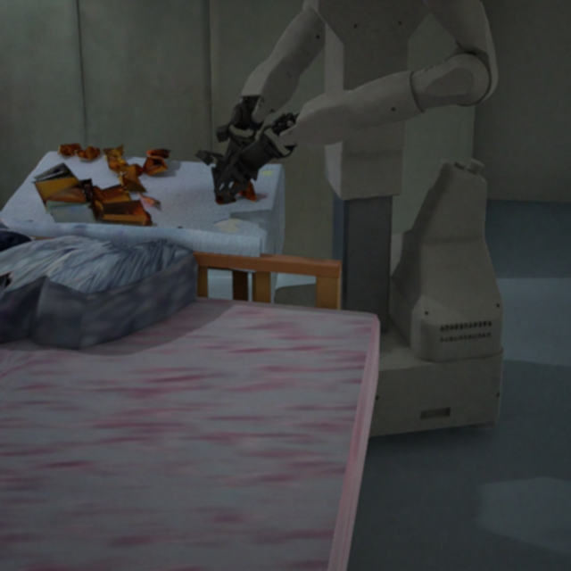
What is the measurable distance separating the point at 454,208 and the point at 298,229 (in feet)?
3.317

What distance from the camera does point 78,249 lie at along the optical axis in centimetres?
344.2

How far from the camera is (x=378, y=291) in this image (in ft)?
12.603

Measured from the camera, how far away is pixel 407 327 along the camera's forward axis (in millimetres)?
3834

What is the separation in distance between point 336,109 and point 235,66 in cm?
122.3

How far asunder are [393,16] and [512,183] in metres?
1.874

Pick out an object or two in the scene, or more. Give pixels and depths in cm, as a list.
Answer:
- crumpled blanket (53,310): 329.0 cm
- pale blue cloth cover (248,245): 346.7 cm
- folded orange-brown paper (158,165): 408.9 cm
- wooden bed rail (329,291): 344.9 cm

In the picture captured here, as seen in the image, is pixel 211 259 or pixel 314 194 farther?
pixel 314 194

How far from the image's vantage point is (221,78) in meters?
4.555

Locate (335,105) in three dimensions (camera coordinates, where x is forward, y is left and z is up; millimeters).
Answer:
(3368, -108, 393)

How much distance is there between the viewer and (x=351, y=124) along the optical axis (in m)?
3.381

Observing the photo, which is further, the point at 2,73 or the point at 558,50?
the point at 558,50

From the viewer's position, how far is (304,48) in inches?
151.03

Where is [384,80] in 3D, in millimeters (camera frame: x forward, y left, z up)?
(3336, -215, 443)

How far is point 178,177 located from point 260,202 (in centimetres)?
27.7

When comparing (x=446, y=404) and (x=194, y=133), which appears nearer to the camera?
(x=446, y=404)

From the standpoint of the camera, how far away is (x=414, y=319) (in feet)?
12.346

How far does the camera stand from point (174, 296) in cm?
342.5
